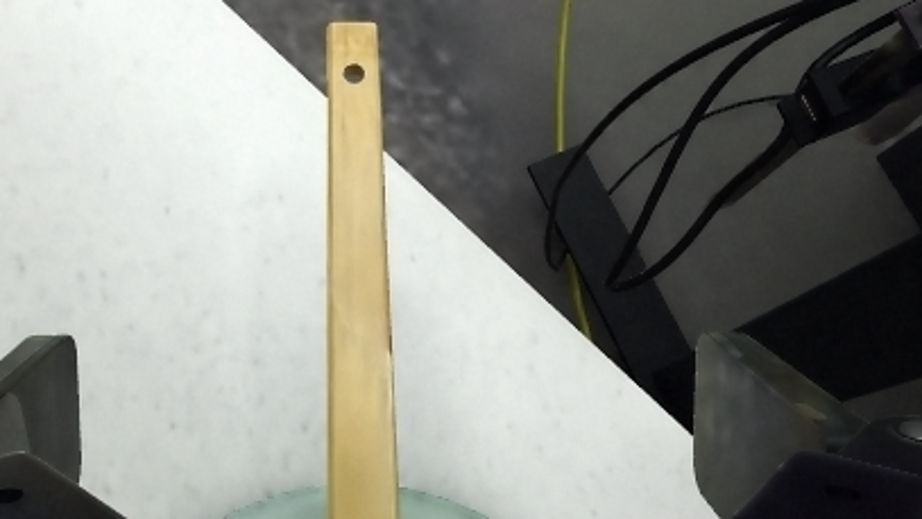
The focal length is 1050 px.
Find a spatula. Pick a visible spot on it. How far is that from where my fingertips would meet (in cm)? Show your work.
Where the fingertips would meet: pixel (373, 369), depth ~ 15.8 cm
Spatula: pixel (347, 230), depth ~ 24.3 cm
Forward = object depth - fingertip depth = 24.3 - 15.8 = 8.5 cm
Right of the fingertips ~ -0.2 cm
Down from the fingertips ~ -1.2 cm
Total distance = sqrt(forward**2 + right**2 + down**2) = sqrt(8.5**2 + (-0.2)**2 + (-1.2)**2) = 8.6 cm
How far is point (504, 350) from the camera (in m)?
0.325
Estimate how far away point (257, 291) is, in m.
0.332
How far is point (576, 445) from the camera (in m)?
0.315
